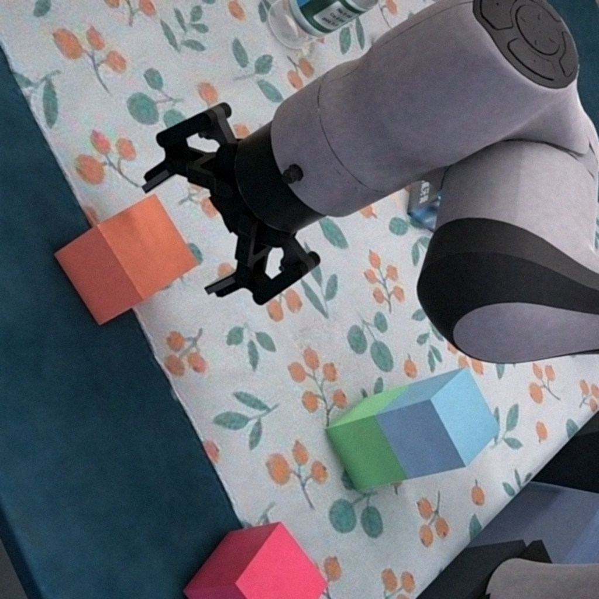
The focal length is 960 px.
- From where the camera is, is the spot at (285, 552) the more distant one compared to the green cube near (370, 466)?
A. Yes
B. No
- B
- What is the depth value of the orange cube near (110, 255)?
A. 40.8 cm
B. 75.9 cm
- B
- Depth estimate for the light blue cube near (457, 420), please.
A. 189.4 cm
B. 280.0 cm
C. 128.1 cm
D. 86.6 cm
- D
- Is distance camera to the spot at (66, 2) smaller than 180 cm?
A. No
B. Yes
- B
- From where this photo was taken, how far away is the spot at (45, 57)?
A. 789.7 cm
B. 85.6 cm
C. 376.6 cm
D. 179.6 cm
- B
- Please tell me the depth of the spot at (303, 169) as seen from the camera.
A. 267.5 cm
B. 60.0 cm
C. 565.1 cm
D. 126.6 cm
- B
- From where this photo was taken, how far away is the spot at (410, 97)?
A. 53.5 cm
B. 80.0 cm
- A
